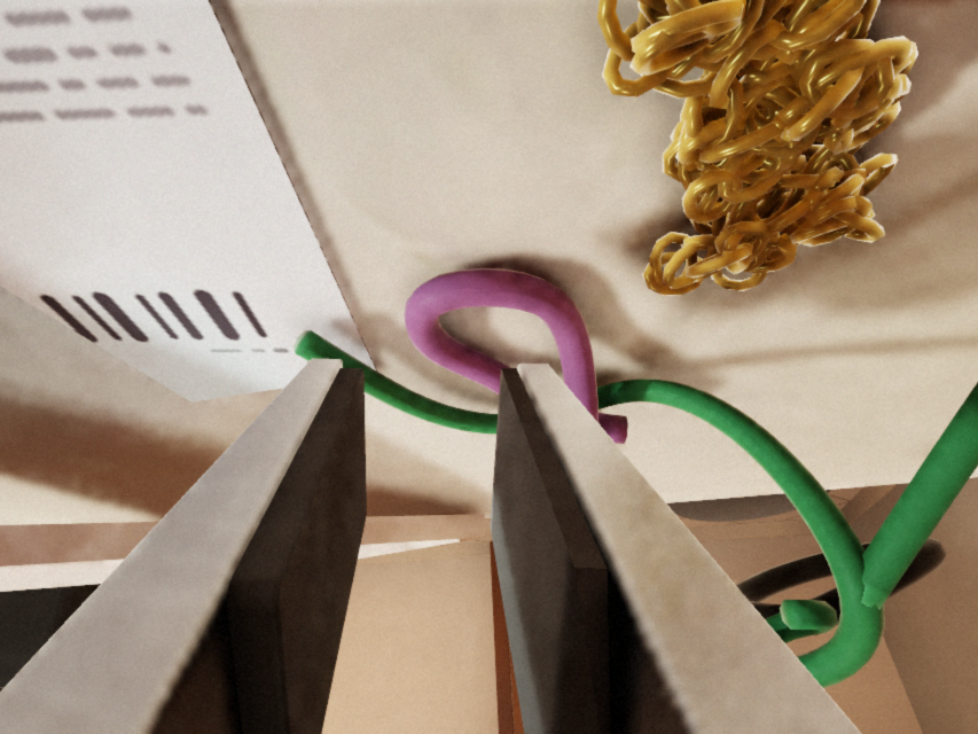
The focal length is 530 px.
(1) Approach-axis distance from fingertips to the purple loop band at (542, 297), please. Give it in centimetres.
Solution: 2.1 centimetres from the fingertips.
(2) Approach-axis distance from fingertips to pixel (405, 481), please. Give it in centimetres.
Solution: 8.7 centimetres from the fingertips.
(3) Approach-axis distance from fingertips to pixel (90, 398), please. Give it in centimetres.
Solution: 5.5 centimetres from the fingertips.
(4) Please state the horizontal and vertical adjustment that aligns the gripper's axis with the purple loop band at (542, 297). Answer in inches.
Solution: It's 0.7 inches right and 0.6 inches up in the gripper's frame.
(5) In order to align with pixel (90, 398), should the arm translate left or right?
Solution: From what I can see, left.
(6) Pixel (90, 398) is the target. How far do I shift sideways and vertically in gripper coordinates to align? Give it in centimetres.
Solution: The sideways and vertical offset from the gripper's axis to pixel (90, 398) is 8.3 centimetres left and 1.5 centimetres down.
